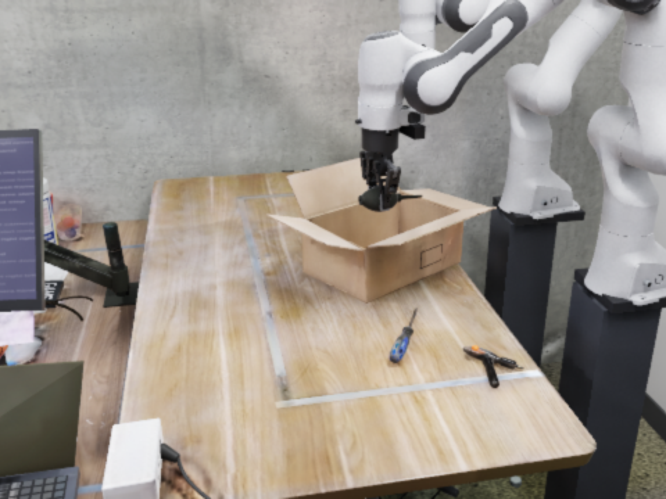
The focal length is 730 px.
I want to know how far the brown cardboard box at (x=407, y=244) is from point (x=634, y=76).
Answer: Approximately 0.57 m.
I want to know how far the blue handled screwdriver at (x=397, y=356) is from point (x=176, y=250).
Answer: Approximately 0.74 m.
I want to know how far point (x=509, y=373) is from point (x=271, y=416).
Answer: Approximately 0.44 m.
